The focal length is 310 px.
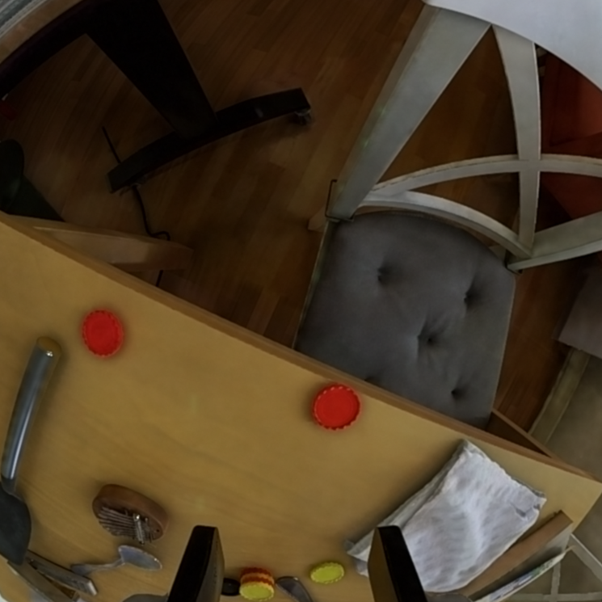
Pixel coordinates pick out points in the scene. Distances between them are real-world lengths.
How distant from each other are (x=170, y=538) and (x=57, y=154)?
49.68 inches

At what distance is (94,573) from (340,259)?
1.799 ft

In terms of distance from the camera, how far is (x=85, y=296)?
181mm

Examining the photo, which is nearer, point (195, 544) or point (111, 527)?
point (195, 544)

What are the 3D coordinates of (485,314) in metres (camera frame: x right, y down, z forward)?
(0.313, 0.018, 0.468)

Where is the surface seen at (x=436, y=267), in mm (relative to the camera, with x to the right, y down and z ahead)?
(210, -54, 453)

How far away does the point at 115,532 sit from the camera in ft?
0.59

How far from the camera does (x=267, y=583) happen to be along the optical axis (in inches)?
7.91

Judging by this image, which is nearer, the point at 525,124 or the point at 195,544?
the point at 195,544

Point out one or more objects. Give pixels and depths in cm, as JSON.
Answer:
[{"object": "black spatula", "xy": [6, 533], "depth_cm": 16.9}, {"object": "white cloth", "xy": [492, 503], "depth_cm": 19.5}, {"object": "white chair", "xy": [375, 149], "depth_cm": 26.5}]

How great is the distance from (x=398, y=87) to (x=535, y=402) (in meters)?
1.42

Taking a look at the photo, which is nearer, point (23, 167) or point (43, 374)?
point (43, 374)

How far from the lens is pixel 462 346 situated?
0.47m

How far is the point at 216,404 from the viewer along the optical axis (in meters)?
0.20

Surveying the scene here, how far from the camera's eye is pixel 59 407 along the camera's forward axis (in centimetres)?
18.9

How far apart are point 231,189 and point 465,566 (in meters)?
0.99

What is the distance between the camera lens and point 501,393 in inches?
40.50

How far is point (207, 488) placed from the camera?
0.665 feet
